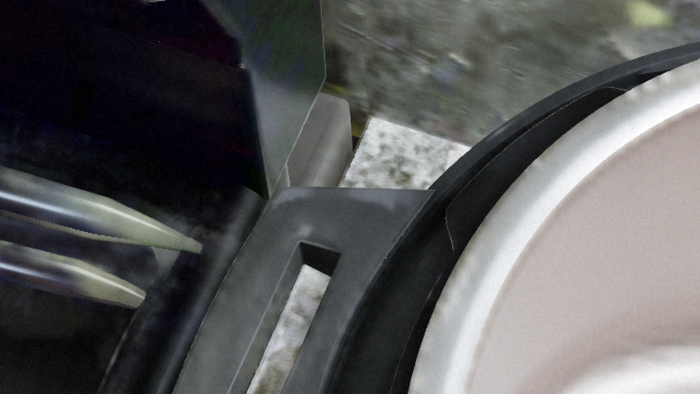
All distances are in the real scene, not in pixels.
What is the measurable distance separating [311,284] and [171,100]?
0.116 metres

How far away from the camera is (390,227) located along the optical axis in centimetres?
20.5

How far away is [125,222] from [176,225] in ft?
0.057

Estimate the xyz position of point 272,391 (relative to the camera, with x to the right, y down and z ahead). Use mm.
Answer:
(-31, 77, 386)

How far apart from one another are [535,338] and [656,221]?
4.2 cm

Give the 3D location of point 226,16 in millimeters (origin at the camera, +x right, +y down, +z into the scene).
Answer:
(-34, -49, 273)

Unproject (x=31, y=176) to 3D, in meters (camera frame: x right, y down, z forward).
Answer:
(-0.114, -0.007, 0.357)

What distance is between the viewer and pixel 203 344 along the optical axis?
19.6cm

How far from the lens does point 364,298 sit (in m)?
0.198

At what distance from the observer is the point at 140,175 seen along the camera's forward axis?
35.8 centimetres

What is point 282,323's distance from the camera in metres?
0.402

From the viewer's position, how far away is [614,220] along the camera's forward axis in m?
0.218

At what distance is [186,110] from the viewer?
32.8cm

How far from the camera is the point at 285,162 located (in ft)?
1.170

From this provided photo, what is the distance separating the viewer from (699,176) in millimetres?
220

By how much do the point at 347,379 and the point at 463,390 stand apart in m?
0.035
